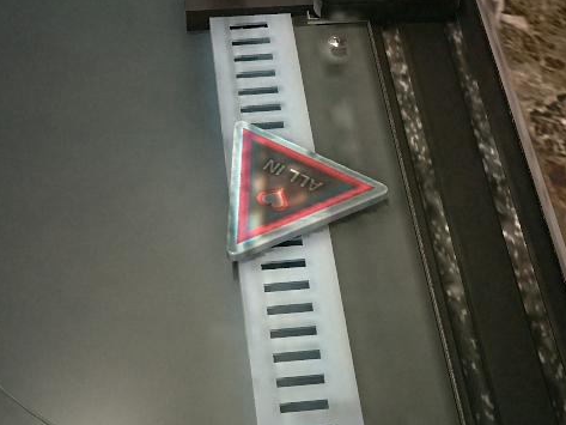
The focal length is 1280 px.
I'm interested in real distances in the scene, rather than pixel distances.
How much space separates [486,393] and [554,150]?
12.9 cm

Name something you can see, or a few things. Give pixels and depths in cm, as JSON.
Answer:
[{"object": "triangle token", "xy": [261, 202], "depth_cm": 52.5}]

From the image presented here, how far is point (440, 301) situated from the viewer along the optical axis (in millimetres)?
505

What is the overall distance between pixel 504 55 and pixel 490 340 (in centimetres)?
16.2

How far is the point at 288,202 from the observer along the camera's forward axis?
0.525 metres

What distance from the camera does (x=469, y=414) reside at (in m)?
0.471

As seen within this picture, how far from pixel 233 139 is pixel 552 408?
17.5 cm

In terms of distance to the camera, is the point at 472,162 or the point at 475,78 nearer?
the point at 472,162

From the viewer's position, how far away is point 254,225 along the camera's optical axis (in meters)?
0.517

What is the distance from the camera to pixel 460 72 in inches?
23.37

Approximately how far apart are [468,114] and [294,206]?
0.101 m

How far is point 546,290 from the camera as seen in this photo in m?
0.509

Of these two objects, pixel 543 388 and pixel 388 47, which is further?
pixel 388 47

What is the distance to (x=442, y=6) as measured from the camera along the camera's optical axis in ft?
1.979

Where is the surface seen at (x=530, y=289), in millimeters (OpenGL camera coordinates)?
(99, -31, -513)

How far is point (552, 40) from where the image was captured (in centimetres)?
60.5

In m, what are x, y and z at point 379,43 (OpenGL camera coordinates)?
(0.045, 0.079, -0.601)

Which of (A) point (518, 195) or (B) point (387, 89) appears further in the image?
(B) point (387, 89)
